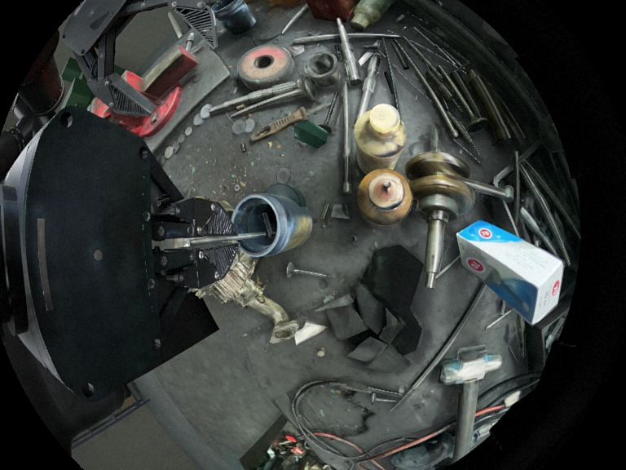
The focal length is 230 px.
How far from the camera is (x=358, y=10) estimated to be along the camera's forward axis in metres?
0.254

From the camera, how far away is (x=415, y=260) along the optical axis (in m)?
0.273

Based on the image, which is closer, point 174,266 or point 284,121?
point 174,266

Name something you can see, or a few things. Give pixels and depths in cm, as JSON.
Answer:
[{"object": "hammer", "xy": [468, 377], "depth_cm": 22.5}, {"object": "crankshaft", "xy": [434, 201], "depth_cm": 21.7}, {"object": "black angular sheet", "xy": [389, 335], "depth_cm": 26.0}, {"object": "grinding wheel", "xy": [255, 56], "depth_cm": 30.7}, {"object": "white scrap", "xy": [311, 329], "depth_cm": 32.8}]

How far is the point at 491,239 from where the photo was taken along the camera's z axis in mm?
203

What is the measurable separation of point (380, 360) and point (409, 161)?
0.885 ft

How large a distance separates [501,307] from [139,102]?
0.541 meters

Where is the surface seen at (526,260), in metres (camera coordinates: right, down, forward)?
(0.208, 0.025, 0.149)

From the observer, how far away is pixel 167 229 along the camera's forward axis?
0.309 feet

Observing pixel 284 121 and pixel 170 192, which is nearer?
pixel 170 192

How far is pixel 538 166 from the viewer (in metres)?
0.200

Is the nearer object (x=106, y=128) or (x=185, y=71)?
(x=106, y=128)

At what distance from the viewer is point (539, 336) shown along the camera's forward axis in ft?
0.625

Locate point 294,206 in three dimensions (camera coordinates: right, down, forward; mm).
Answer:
(-22, -35, 275)

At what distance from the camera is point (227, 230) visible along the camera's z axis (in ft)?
0.555

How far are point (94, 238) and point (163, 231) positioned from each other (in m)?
0.051

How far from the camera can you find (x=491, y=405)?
0.764ft

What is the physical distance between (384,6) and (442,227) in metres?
0.408
